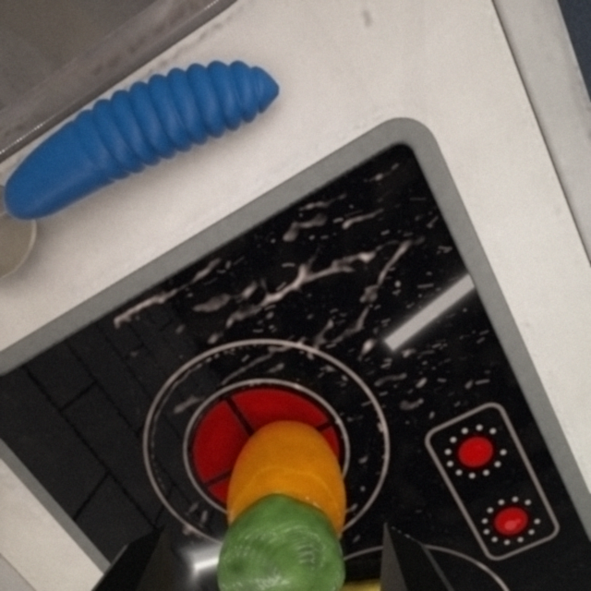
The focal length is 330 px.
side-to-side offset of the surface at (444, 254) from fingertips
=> Right by 5.6 centimetres.
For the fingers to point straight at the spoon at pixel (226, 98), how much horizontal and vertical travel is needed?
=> Left by 1.4 centimetres, then up by 12.1 centimetres.
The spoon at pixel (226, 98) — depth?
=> About 9.1 centimetres.
